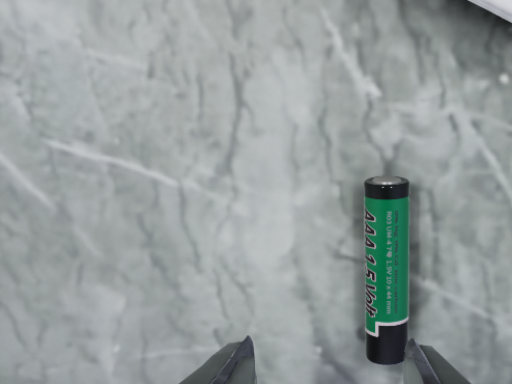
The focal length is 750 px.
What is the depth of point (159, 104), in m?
0.169
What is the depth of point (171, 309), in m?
0.184
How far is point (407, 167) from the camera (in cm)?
17.0
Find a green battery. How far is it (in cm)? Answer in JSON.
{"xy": [389, 310], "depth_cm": 16.9}
